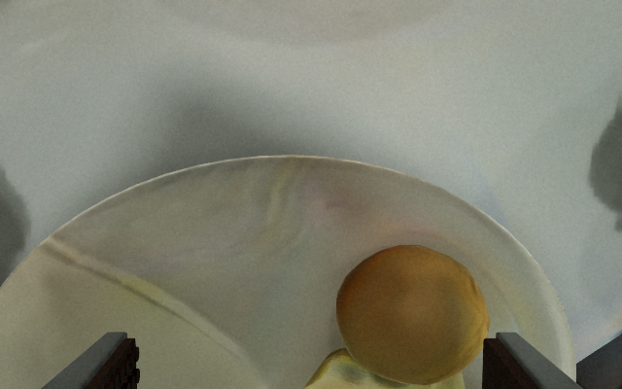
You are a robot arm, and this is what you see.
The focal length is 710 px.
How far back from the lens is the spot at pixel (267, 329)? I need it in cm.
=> About 30.4cm.
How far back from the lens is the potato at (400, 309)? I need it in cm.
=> About 25.2cm.
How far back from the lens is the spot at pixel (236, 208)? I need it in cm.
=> About 26.0cm.
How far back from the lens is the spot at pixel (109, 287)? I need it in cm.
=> About 27.7cm.
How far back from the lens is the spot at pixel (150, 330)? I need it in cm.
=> About 29.8cm.
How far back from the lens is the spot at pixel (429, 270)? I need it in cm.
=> About 25.7cm.
